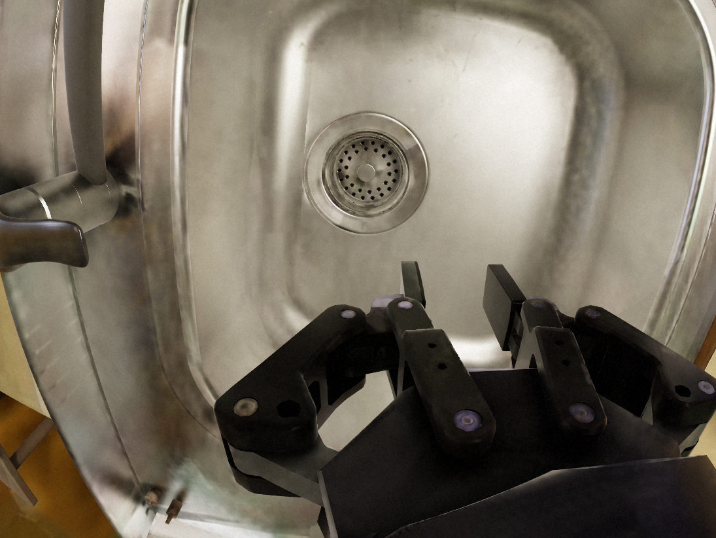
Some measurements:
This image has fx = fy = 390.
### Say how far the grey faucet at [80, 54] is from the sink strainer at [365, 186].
About 30.0 centimeters.

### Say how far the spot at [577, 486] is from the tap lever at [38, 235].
About 18.4 centimeters.

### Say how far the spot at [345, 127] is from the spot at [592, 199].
About 24.5 centimeters.

